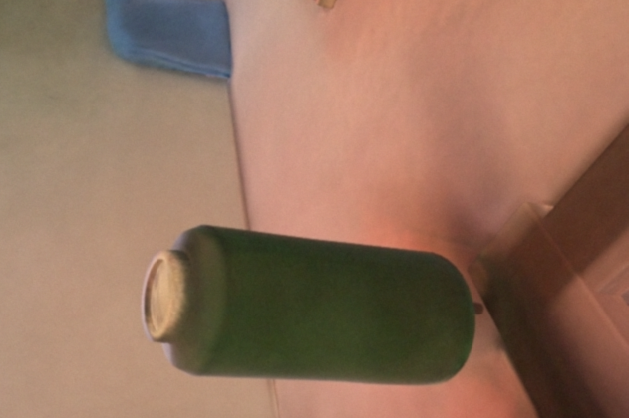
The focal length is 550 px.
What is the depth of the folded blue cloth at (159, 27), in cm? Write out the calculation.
Actual span ≈ 18.3 cm
Opposite edges: (106, 17), (231, 42)
Span in pixels = sqrt((231 - 106)^2 + (42 - 17)^2) = 127 px
Depth = focal length * actual span / span in pixels = 550 * 18.3 / 127 = 79.3 cm
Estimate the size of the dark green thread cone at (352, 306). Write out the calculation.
Actual span ≈ 10.7 cm
Opposite edges: (141, 298), (475, 312)
Span in pixels = sqrt((475 - 141)^2 + (312 - 298)^2) = 334 px
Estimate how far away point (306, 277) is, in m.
0.155
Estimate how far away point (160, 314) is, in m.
0.153
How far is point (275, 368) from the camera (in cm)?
15.5
